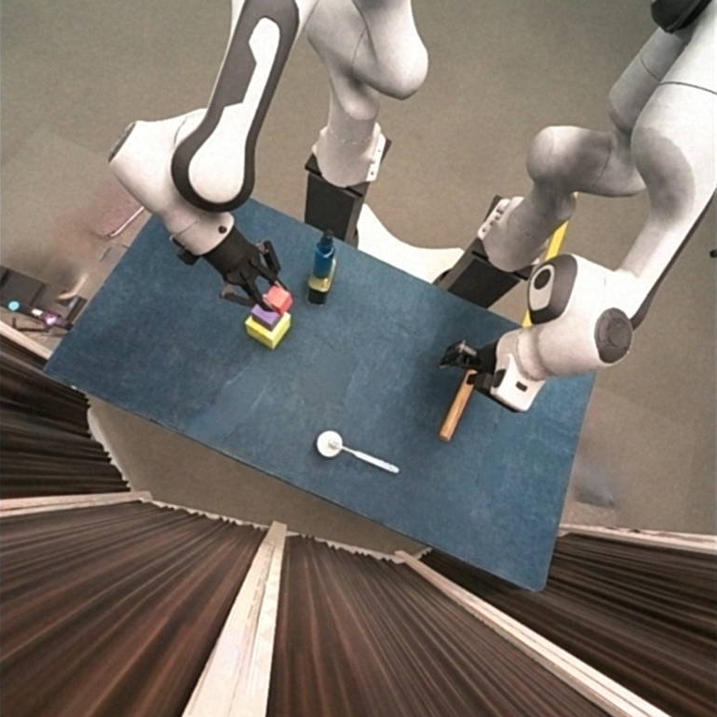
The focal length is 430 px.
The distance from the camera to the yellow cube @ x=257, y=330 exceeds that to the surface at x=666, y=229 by 34 centimeters.
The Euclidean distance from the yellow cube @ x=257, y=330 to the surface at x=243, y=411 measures 18 centimeters.
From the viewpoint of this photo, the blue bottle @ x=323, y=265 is 90 centimeters away.
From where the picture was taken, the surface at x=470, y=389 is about 102 centimeters away.
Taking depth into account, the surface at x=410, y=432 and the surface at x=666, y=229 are 62 centimeters apart.
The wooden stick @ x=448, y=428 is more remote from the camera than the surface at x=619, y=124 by 25 centimeters.
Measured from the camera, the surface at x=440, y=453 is 99 centimeters away.
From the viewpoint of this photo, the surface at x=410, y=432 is 99 centimeters away.
